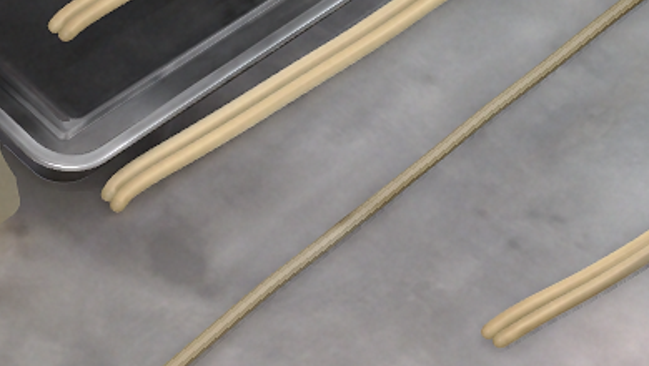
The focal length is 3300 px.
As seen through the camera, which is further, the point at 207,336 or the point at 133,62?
the point at 133,62

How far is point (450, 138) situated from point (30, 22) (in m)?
0.299

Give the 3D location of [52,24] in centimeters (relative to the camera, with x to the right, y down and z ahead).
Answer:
(-18.1, -10.6, 219.1)

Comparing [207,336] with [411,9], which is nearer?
[207,336]

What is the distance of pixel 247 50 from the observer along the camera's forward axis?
2218 millimetres

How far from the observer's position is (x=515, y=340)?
2142mm

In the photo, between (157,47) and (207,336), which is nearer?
(207,336)

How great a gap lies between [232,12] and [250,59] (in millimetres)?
86

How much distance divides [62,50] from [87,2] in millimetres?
58

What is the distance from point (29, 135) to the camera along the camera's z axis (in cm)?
215.2

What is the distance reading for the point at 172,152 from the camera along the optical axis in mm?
2203

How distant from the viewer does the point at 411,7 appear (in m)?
2.305

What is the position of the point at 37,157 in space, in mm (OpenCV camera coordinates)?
(-186, -17, 2141)

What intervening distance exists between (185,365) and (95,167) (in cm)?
16.3

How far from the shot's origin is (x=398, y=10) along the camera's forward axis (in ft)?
7.559

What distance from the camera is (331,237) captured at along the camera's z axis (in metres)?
2.171

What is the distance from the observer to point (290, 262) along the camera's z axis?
2.154 metres
